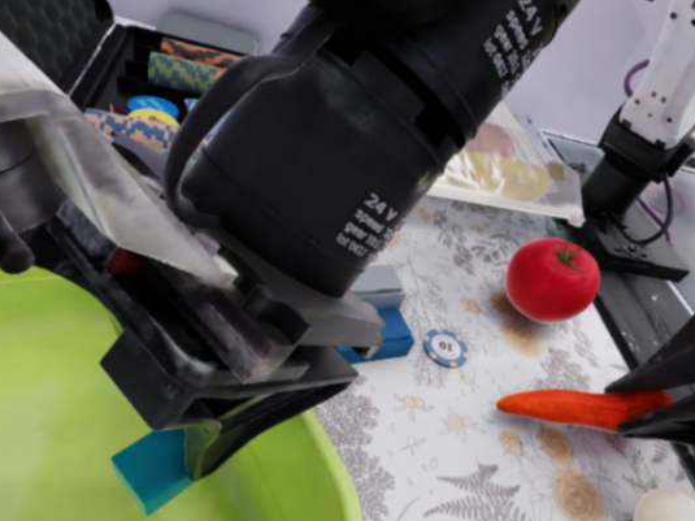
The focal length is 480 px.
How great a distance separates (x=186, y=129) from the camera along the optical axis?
80 millimetres

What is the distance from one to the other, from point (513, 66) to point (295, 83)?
0.180 ft

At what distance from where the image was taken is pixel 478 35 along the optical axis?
4.60 inches

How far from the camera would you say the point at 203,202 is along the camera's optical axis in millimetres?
125

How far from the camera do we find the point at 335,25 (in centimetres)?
10.8

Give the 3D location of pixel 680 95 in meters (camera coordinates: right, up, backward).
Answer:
(0.288, 0.139, -0.424)

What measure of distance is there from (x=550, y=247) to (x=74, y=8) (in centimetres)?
53.4

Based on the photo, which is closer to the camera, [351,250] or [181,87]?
[351,250]

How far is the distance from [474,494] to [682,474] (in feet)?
0.631

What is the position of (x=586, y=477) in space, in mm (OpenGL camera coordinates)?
(176, -161, -333)

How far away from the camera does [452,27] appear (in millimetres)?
115

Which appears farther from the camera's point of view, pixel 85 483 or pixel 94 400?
pixel 94 400

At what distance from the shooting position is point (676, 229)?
2.280ft

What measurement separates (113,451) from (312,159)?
23.0cm

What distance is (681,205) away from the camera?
768 mm

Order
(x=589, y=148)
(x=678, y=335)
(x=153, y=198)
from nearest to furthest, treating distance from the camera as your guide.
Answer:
(x=153, y=198), (x=678, y=335), (x=589, y=148)

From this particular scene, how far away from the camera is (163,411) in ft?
0.307
